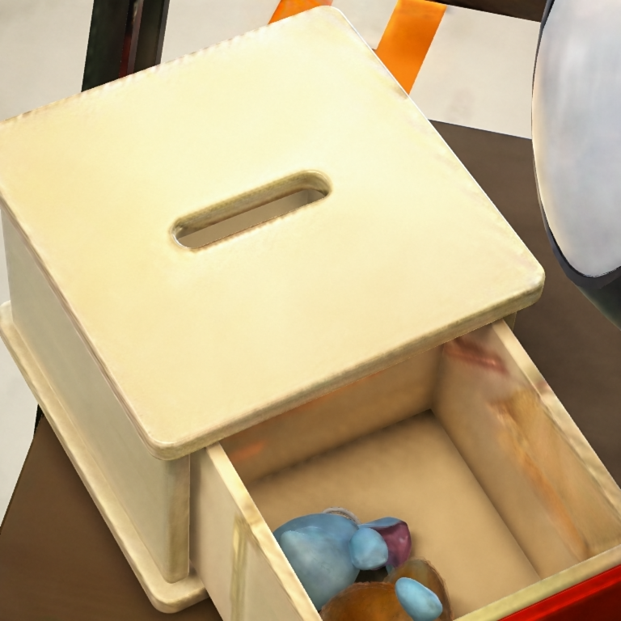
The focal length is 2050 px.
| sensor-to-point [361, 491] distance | 74 cm. |
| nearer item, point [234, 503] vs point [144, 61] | Point [234, 503]. |
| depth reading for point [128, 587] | 73 cm. |
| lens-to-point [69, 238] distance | 69 cm. |
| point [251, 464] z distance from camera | 73 cm. |
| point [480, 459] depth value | 74 cm. |
